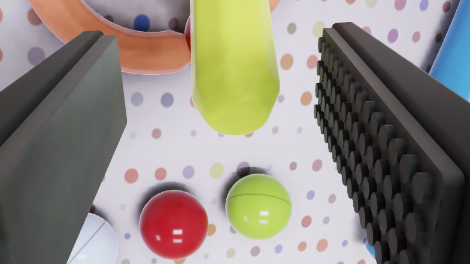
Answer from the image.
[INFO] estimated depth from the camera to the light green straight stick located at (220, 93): 9.8 centimetres
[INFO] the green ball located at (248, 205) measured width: 3.4 centimetres
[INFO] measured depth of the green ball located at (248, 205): 24.7 centimetres
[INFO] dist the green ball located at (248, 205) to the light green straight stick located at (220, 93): 15.4 centimetres
